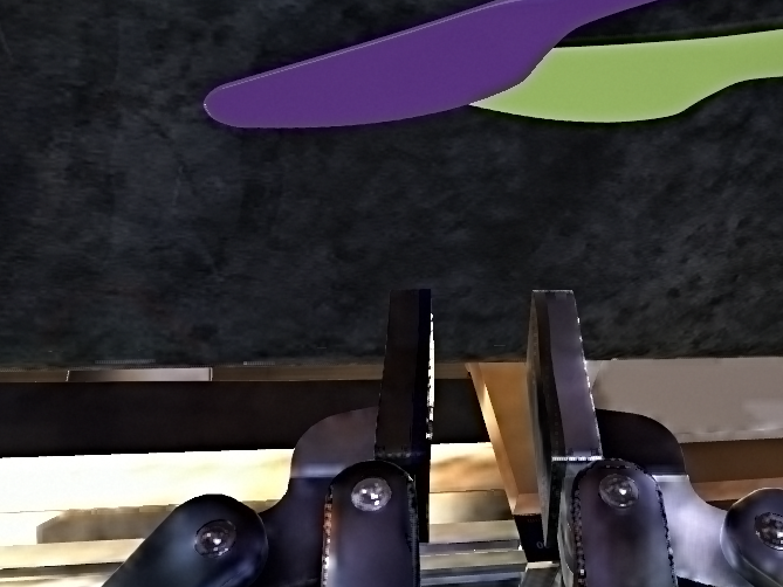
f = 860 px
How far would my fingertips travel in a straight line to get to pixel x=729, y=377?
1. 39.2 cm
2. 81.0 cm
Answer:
1.
